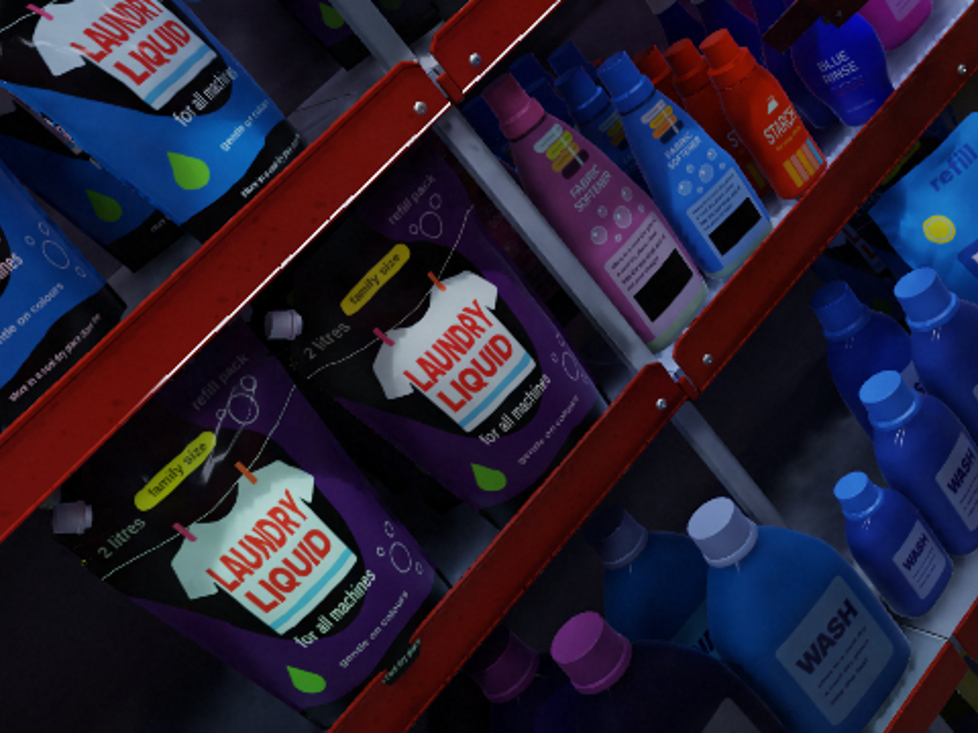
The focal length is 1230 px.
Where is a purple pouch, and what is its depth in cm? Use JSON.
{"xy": [286, 550], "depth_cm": 87.8}
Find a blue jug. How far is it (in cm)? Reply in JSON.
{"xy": [809, 619], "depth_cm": 101.2}
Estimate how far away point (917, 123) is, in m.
1.161
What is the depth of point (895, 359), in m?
1.197
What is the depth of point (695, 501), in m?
1.455
